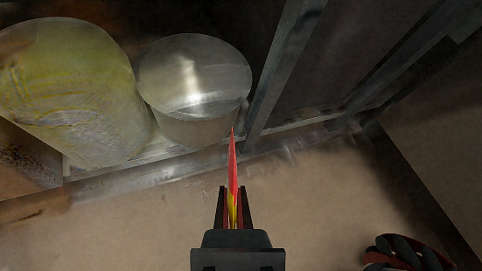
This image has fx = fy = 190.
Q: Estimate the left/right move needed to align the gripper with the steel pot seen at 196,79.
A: left by 6.8 centimetres
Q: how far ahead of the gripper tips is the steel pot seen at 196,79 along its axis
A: ~29.3 centimetres
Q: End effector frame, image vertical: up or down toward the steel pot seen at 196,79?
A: up
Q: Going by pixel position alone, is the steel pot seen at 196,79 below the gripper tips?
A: no
